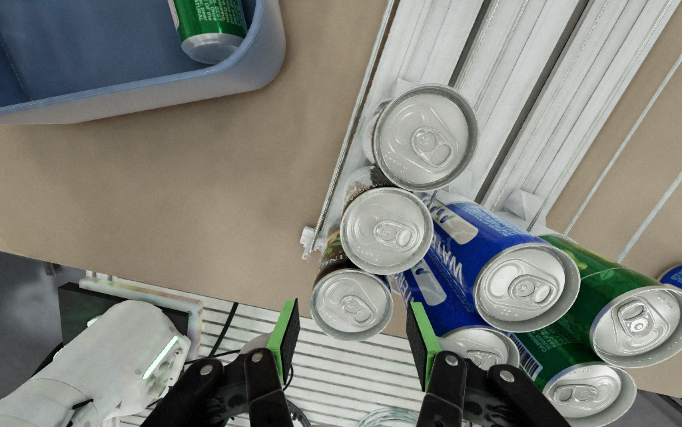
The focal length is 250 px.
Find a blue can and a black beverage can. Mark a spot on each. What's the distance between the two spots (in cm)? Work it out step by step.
Blue can: at (533, 271), depth ≈ 12.5 cm
Black beverage can: at (391, 245), depth ≈ 13.9 cm
Difference across the image ≈ 7.0 cm
Depth difference = 13.9 − 12.5 = 1.4 cm
Straight-line distance = √(difference across the image² + depth difference²) = √(7.0² + 1.4²) = 7.1 cm
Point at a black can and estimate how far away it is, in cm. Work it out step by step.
Location: (417, 133)
Edges: (390, 101), (462, 174)
Span in pixels = √((462 − 390)² + (174 − 101)²) = 103 px
Actual span ≈ 5.2 cm
Depth = focal length × actual span / span in pixels = 250 × 5.2 / 103 = 12.6 cm
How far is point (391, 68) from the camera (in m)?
0.217
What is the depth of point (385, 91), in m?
0.223
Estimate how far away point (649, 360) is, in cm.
13.8
